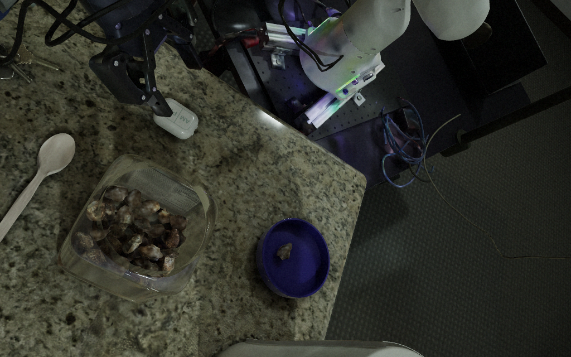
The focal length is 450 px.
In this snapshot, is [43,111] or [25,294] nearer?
[25,294]

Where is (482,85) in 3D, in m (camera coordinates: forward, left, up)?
(1.498, -0.654, 0.309)

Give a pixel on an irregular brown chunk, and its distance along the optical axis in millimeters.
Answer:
(136, 241), 505 millimeters

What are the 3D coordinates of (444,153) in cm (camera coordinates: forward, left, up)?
(140.2, -49.6, 7.7)

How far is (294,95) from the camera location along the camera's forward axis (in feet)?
3.490

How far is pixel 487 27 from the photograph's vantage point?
0.919 meters

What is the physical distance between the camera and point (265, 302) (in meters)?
0.633

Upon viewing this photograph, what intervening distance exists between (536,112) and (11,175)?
3.877ft

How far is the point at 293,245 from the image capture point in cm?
68.1

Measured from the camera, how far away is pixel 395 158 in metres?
1.196

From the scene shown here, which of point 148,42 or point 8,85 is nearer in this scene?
point 148,42

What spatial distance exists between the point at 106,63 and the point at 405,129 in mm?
942

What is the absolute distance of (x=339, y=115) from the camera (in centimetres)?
112.0

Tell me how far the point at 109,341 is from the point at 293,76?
0.739m

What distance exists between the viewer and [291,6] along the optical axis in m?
1.165

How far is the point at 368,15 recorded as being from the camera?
2.814 ft

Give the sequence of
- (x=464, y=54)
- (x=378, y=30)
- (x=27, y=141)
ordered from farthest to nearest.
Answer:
(x=464, y=54) > (x=378, y=30) > (x=27, y=141)

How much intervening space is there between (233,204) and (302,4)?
741 mm
